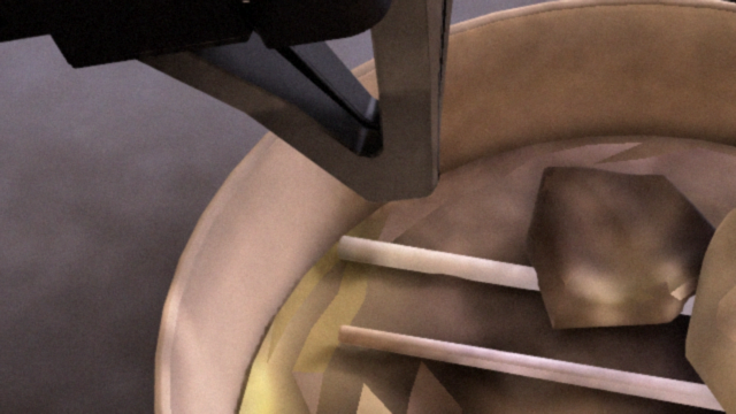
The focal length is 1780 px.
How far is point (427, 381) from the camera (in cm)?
42.2
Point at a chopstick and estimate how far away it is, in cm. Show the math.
Position in the image: (467, 358)
Endpoints: (338, 331), (715, 398)
Size in pixels = sqrt((715 - 338)**2 + (398 - 331)**2) = 383 px
Real size ~ 8.9 cm
Depth = focal length * real size / size in pixels = 1780 * 8.9 / 383 = 41.4 cm
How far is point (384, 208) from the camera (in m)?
0.457
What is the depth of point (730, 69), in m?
0.451
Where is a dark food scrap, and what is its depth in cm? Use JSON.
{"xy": [606, 240], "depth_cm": 43.3}
